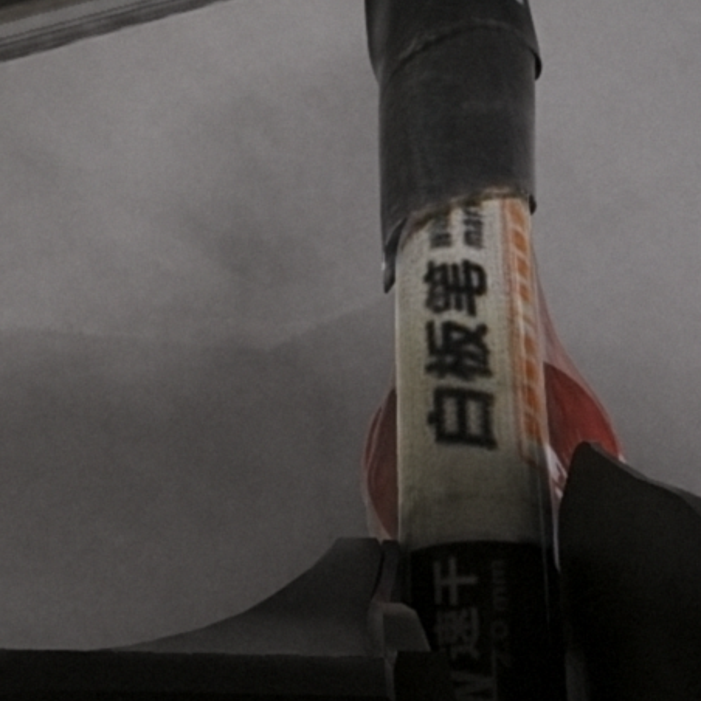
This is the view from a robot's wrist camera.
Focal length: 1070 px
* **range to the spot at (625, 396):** 20.5 cm
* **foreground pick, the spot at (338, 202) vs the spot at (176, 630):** The spot at (176, 630)
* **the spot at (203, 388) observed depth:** 19.5 cm
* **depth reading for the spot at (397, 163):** 11.6 cm
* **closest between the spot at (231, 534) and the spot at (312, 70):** The spot at (231, 534)
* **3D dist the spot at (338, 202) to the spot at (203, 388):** 5.7 cm
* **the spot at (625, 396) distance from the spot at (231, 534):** 8.0 cm
